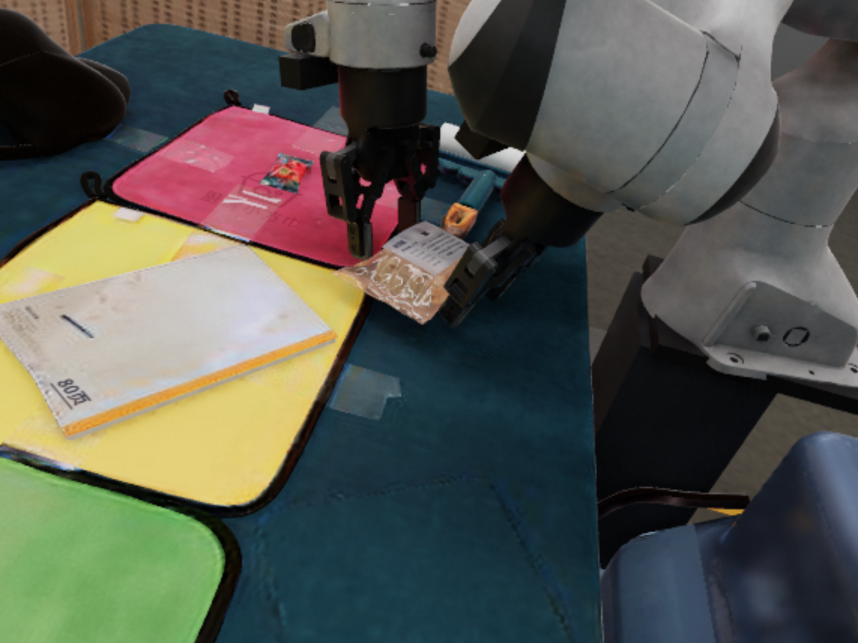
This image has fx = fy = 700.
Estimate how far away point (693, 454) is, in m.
0.736
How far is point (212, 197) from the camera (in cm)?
71.3
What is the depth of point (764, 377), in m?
0.646
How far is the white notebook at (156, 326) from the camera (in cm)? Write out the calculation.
Actual size: about 20.9 cm
Opposite edges: (29, 374), (282, 280)
Apparent size = sqrt((282 - 29)^2 + (374 - 280)^2) = 270 px
Depth = focal length * actual size / apparent size = 700 * 20.9 / 270 = 54.2 cm
